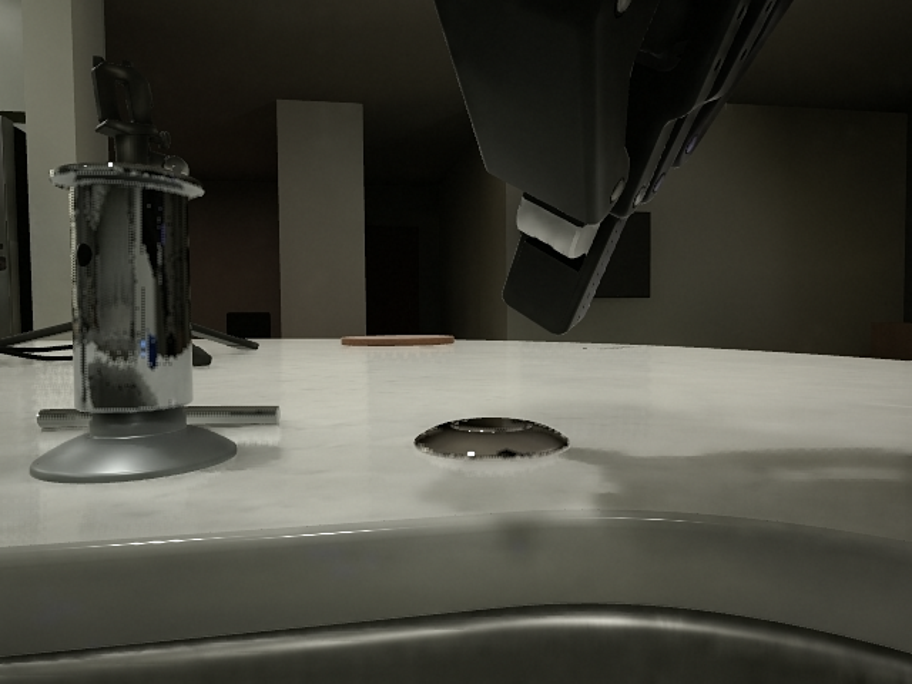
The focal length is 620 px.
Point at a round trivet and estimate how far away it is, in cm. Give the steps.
Location: (356, 342)
Opposite edges: (340, 340), (454, 340)
Size in the image = 454 - 340 = 114 px
True size ≈ 16.8 cm
Depth = focal length * true size / size in the image = 620 * 16.8 / 114 = 91.4 cm
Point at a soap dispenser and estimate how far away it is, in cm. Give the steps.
Location: (156, 372)
Opposite edges: (126, 162), (126, 412)
Size in the image = 412 - 162 = 250 px
True size ≈ 6.3 cm
Depth = focal length * true size / size in the image = 620 * 6.3 / 250 = 15.6 cm
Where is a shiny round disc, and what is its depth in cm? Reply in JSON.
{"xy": [513, 426], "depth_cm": 18.3}
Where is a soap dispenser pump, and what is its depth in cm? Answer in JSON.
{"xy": [141, 446], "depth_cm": 15.9}
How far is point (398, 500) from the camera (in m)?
0.13
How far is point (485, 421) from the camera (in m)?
0.19
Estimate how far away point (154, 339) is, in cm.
16.2
